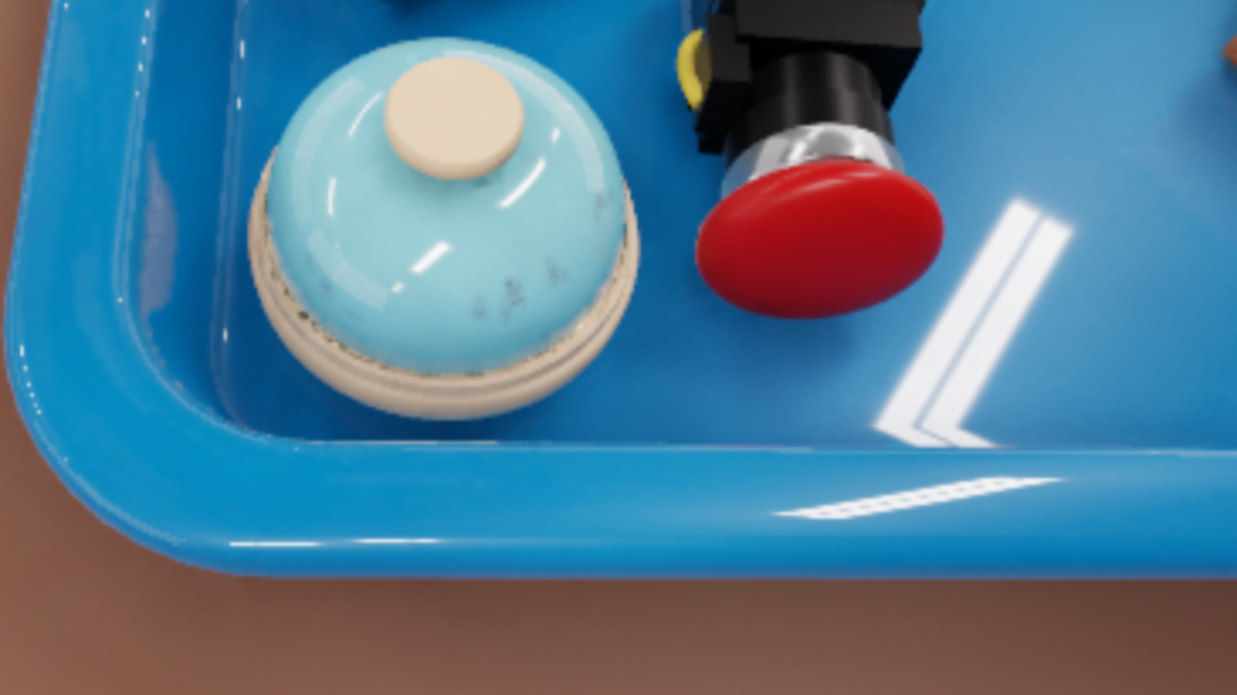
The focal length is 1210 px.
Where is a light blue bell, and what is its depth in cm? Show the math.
Pixel: (415, 289)
Endpoints: (276, 146), (620, 317)
Apparent size = sqrt((620 - 276)^2 + (317 - 146)^2) = 384 px
True size ≈ 6.2 cm
Distance from the camera = focal length * true size / apparent size = 1210 * 6.2 / 384 = 19.5 cm
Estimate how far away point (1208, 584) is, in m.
0.203
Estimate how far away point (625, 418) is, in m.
0.205
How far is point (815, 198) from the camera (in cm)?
18.1
